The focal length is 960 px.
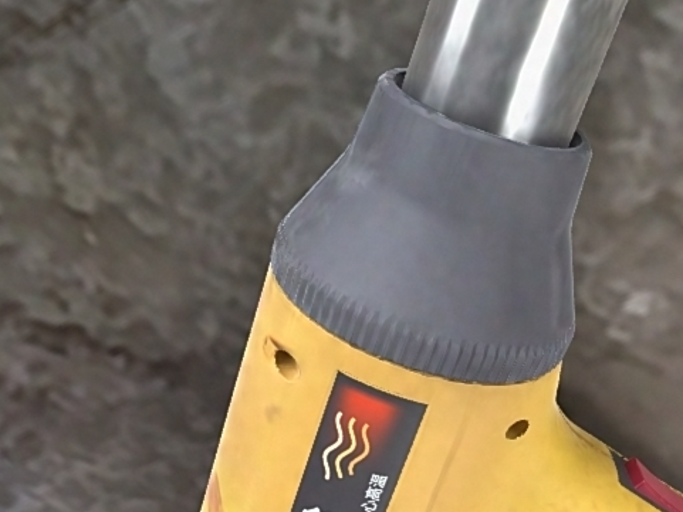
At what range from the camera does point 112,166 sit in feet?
0.706

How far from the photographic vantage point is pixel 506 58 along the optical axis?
0.495 feet

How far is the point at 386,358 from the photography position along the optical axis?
15.8 cm

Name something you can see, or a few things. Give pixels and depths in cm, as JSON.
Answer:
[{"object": "yellow heat gun", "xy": [399, 271], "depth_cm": 15.6}]

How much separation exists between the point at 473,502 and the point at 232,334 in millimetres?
75

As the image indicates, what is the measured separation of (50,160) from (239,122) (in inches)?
1.76

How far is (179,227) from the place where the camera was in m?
0.219

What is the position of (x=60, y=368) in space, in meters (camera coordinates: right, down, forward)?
(-0.069, 0.028, 0.236)

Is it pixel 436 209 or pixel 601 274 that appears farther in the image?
pixel 601 274

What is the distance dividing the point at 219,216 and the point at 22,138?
4.7 cm

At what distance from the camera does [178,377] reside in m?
0.233

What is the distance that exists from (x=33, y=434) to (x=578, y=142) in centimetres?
15.7

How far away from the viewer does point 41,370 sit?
23.7 centimetres

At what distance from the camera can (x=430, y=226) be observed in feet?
0.512

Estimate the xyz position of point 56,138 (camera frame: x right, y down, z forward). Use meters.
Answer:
(-0.063, -0.026, 0.214)

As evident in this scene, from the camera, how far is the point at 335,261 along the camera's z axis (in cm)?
16.1
